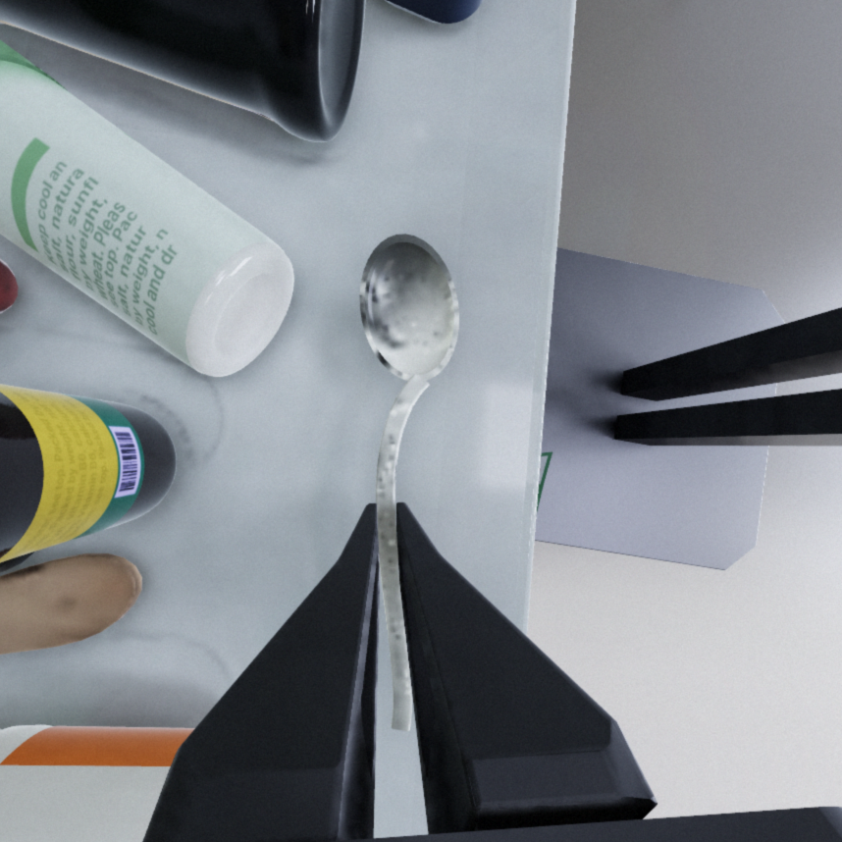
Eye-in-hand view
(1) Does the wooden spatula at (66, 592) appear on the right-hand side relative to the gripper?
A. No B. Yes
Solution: A.
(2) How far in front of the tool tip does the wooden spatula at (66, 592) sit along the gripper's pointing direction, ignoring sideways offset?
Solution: 6mm.
